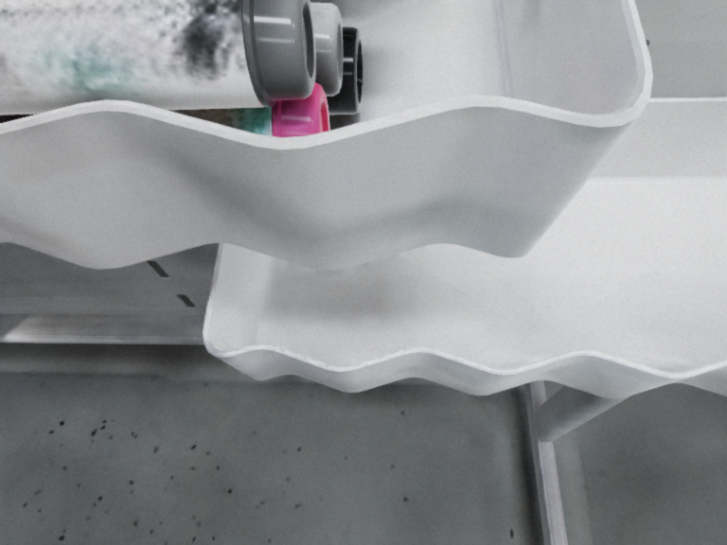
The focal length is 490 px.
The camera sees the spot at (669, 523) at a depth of 62.5cm.
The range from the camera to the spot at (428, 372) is 14.5cm.
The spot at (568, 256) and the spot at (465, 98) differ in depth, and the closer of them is the spot at (465, 98).
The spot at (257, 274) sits 16.8cm from the camera.
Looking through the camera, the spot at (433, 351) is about 12.3cm away.
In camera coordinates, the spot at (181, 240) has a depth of 8.5cm.
